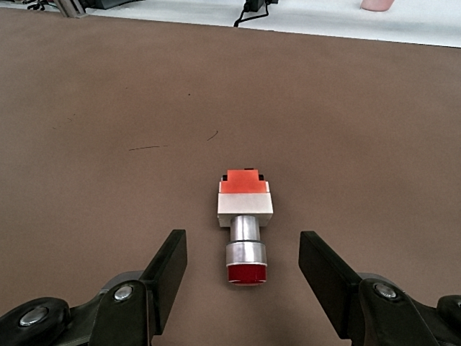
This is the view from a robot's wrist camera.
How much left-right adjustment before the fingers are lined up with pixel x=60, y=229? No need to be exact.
left: 15 cm
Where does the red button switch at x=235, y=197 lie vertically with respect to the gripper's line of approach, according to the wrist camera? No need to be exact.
up: 2 cm
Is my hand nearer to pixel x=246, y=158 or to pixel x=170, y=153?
pixel x=246, y=158
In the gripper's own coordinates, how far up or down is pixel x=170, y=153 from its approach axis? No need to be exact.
up: 5 cm
